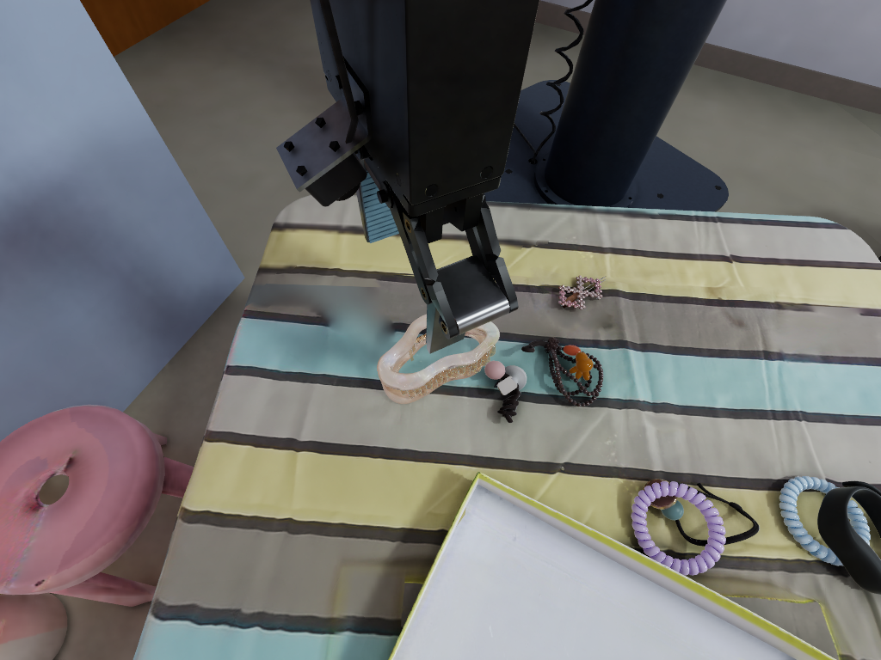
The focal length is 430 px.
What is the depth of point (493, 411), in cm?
33.5
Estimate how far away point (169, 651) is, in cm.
24.9
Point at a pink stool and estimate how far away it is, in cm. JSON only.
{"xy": [51, 554], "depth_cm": 50.3}
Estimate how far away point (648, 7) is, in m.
0.51
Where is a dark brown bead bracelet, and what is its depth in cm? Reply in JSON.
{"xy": [582, 362], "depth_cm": 33.1}
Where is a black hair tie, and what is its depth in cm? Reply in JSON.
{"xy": [516, 377], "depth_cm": 33.1}
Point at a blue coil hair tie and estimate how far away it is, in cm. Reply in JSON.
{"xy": [791, 494], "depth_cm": 29.9}
